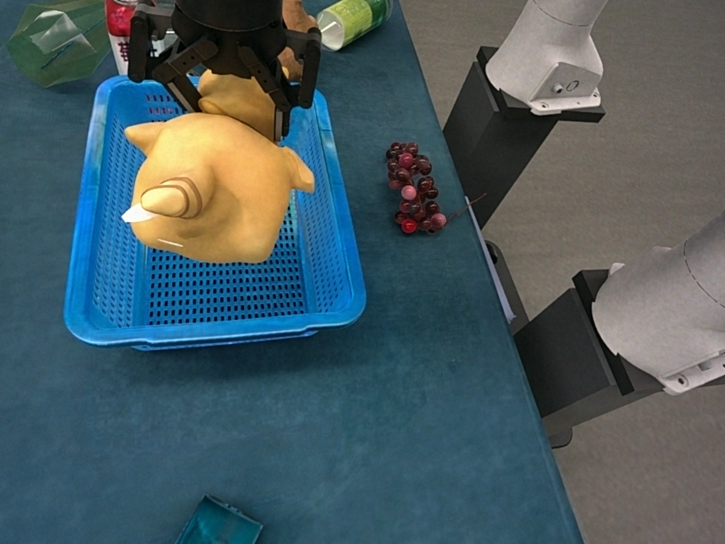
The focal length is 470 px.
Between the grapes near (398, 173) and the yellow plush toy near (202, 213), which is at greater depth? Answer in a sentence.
The grapes are the more distant one.
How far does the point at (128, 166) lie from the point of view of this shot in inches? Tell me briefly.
Estimated at 21.8 inches.
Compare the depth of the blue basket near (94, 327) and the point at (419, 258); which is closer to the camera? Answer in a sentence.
The blue basket near (94, 327) is in front.
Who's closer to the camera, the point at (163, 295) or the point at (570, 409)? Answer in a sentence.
The point at (163, 295) sits closer.
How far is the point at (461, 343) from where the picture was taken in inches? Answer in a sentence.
That's 22.5 inches.
